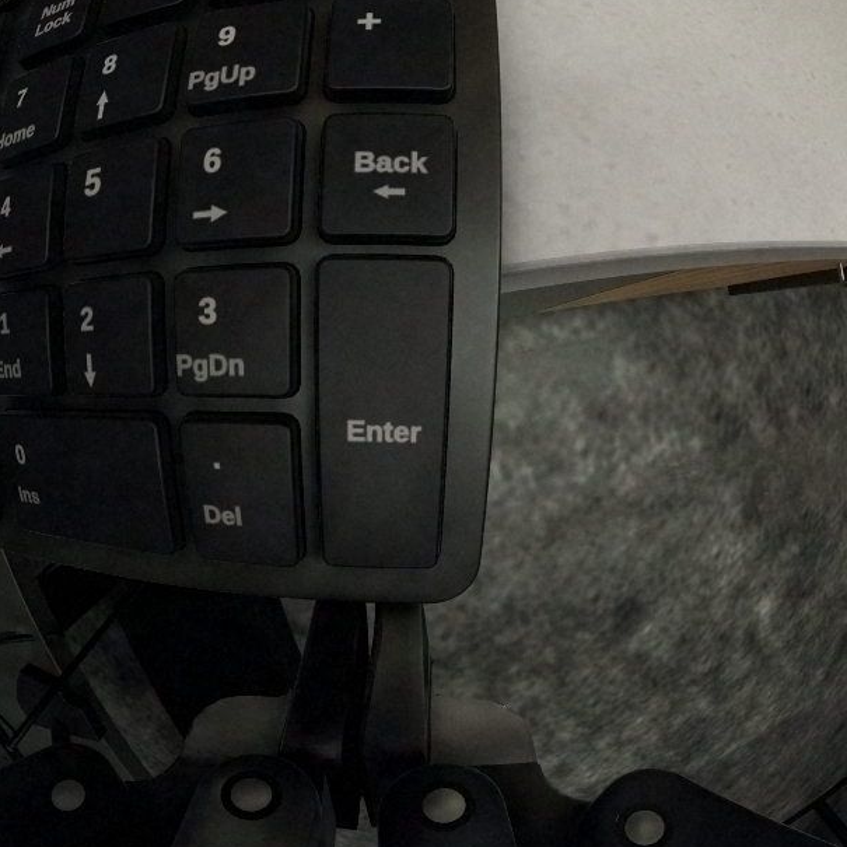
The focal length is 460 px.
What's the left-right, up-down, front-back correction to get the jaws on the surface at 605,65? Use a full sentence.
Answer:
From the current fingertip position, the surface at 605,65 is reached by moving 4.2 cm right, 10.0 cm up and 0.9 cm forward.
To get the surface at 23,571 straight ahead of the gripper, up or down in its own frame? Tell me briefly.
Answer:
Go down.
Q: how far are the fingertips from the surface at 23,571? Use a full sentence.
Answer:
Measured at the fingertips, my distance to the surface at 23,571 is 26.4 cm.
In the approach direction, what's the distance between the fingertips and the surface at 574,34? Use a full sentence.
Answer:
Along the tool axis, the surface at 574,34 sits beyond the tool tip by 1.0 cm.
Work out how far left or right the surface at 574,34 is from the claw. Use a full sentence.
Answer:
The lateral move that lines the hand up with the surface at 574,34 is 3.7 cm right.
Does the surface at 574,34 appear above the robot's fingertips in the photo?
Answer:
Yes.
